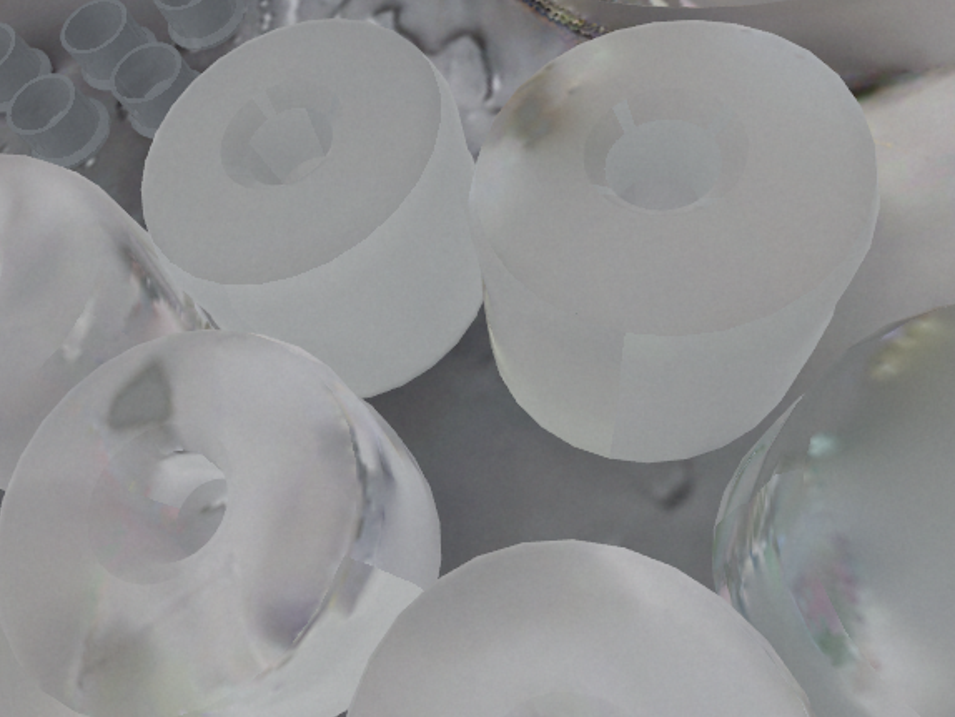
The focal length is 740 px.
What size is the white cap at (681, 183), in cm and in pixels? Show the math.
Actual size ≈ 7.2 cm
Edges: (547, 430), (764, 31)
Size in pixels = √((764 − 547)² + (430 − 31)²) = 454 px
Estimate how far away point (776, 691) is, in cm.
8.0
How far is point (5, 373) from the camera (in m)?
0.115
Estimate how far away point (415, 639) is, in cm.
8.9
